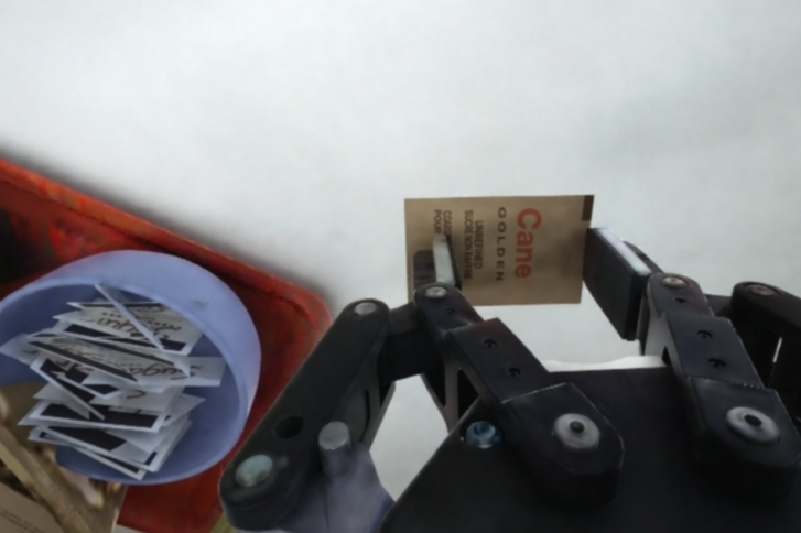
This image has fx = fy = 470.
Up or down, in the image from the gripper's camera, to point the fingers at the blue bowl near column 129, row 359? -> down
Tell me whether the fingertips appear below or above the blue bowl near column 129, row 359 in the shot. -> above
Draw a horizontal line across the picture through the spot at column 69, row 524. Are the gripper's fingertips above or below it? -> above
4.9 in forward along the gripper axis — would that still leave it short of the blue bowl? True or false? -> false
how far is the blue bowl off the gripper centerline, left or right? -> left 8 in
